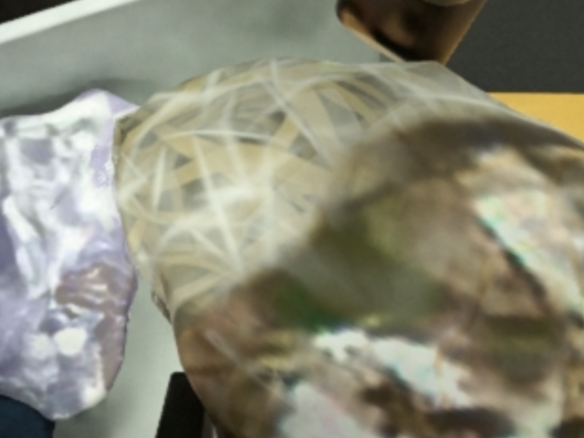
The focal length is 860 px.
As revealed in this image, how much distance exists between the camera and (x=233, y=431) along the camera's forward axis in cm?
13.1

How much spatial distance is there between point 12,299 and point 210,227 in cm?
22.9

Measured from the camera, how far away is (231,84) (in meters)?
0.147

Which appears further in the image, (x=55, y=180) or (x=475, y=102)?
(x=55, y=180)

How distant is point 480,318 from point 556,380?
0.61 inches

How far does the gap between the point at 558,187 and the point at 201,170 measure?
5.8cm

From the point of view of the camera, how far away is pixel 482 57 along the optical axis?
4.393ft

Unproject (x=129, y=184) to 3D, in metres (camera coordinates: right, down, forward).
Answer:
(-0.027, -0.006, 0.142)

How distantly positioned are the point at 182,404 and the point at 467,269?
0.051 meters

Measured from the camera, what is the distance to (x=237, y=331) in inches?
5.09

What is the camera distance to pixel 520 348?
5.35 inches

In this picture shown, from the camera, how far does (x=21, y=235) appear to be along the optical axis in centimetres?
33.9

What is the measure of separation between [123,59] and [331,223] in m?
0.245

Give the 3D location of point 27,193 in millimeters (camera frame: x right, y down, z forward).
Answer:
(-104, -10, 336)

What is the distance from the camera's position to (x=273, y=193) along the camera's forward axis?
13.6cm

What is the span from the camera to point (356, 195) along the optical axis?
5.46 inches

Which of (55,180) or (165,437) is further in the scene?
(55,180)

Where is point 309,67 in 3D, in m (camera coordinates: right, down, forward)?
(0.003, -0.026, 0.148)

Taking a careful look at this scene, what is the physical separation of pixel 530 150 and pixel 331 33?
0.838ft

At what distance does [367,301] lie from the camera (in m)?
0.133
